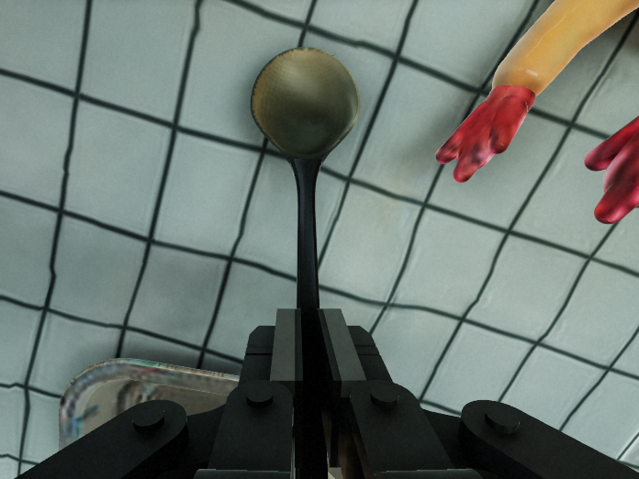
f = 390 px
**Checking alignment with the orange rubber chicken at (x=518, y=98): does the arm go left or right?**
right

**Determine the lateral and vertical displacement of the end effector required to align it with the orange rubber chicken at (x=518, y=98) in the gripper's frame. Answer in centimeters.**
right 6.4 and up 6.8

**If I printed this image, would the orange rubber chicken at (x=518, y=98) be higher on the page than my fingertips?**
yes

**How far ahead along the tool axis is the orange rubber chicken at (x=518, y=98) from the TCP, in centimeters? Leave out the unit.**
3.3

